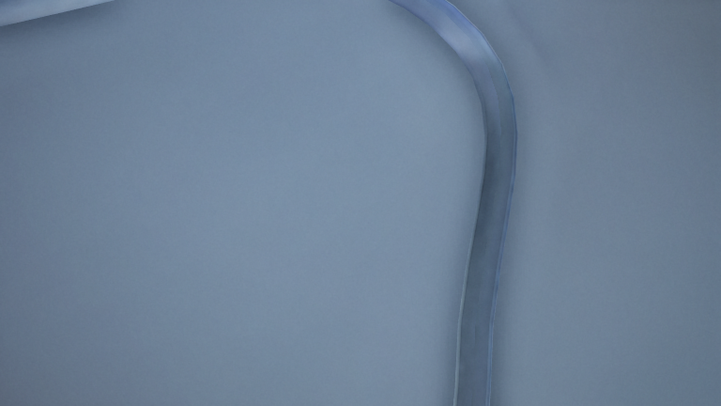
In camera coordinates, the grey plastic strap at (477,314) has a depth of 50.1 centimeters.
The camera depth at point (386,404) is 50.1 centimeters.
From where the picture was taken, point (165,402) is about 50.4 centimeters away.
From the viewpoint of this photo, point (174,283) is 51.6 centimeters away.
Along the camera's viewing axis, point (36,320) is 51.4 centimeters out.
In camera coordinates, point (706,276) has a depth of 51.1 centimeters.
Point (355,92) has a depth from the camera of 53.6 centimeters.
The distance from the camera to point (473,282) is 50.5 centimeters.
